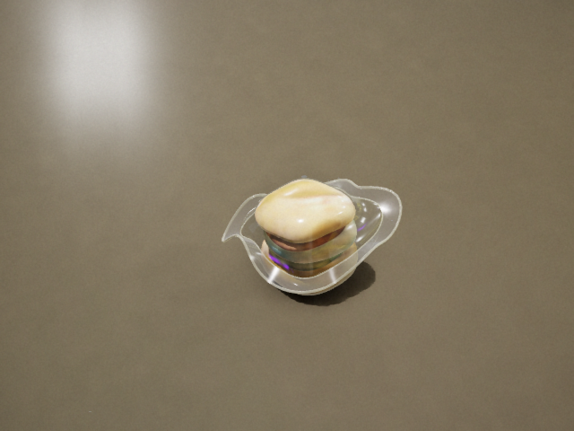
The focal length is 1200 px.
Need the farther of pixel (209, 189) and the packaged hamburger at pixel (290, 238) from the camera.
pixel (209, 189)

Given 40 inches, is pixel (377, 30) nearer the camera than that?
yes

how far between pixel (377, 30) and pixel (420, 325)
6 inches

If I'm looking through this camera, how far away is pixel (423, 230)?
14 inches

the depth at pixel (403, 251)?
13 inches

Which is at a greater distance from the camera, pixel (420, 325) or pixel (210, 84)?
pixel (210, 84)

